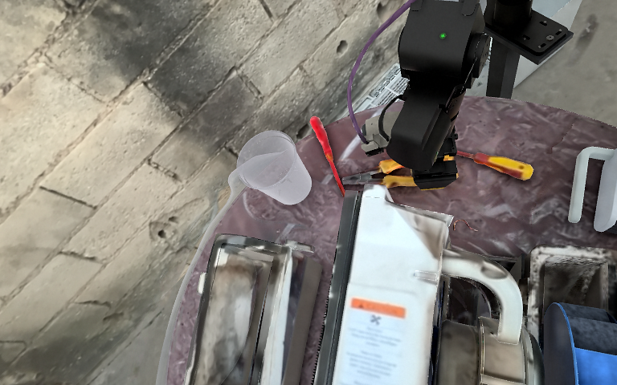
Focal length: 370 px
camera distance the red screwdriver located at (327, 150) minus the open rectangular container located at (234, 342) ... 129 mm
camera distance the yellow handled pliers located at (386, 168) minus the scrub brush located at (608, 187) ... 148 mm
camera distance the translucent plastic cup located at (279, 170) minus pixel (457, 367) ... 411 mm
camera distance pixel (602, 223) minus pixel (402, 54) ... 133 mm
